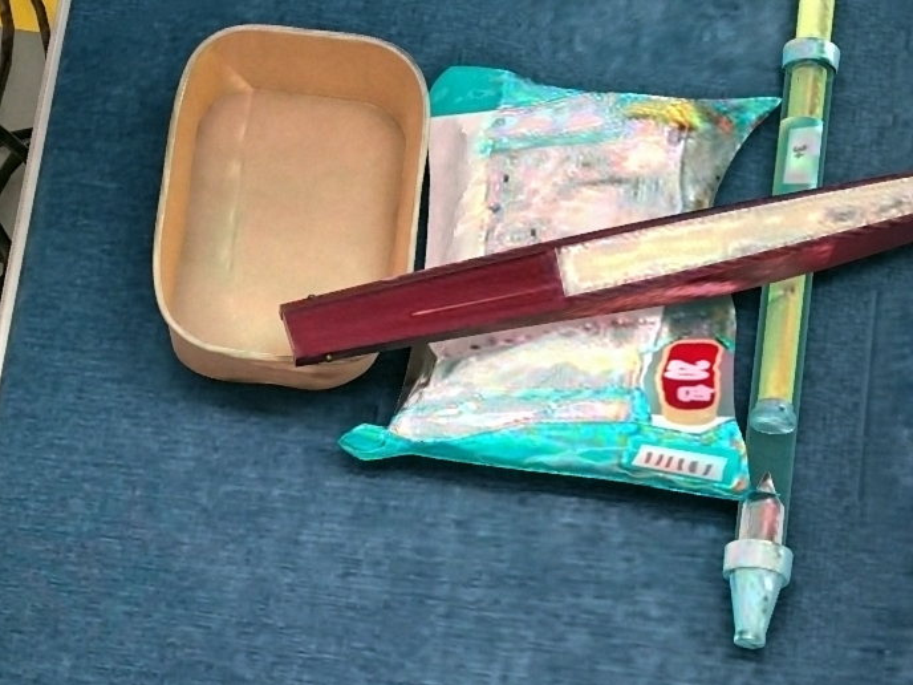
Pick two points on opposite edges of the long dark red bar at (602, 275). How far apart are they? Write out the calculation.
Real size ≈ 3.9 cm
Edge pixels: (593, 231), (610, 314)
Size in pixels = √((610 − 593)² + (314 − 231)²) = 85 px
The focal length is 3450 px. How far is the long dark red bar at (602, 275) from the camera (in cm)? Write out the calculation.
Distance from the camera = focal length × real size ÷ size in pixels = 3450 × 3.9 ÷ 85 = 158.3 cm
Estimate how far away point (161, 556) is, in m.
1.56
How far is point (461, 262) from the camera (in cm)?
155.3
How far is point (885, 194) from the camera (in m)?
1.59
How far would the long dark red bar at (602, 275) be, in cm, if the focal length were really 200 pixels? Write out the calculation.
Distance from the camera = focal length × real size ÷ size in pixels = 200 × 3.9 ÷ 85 = 9.2 cm
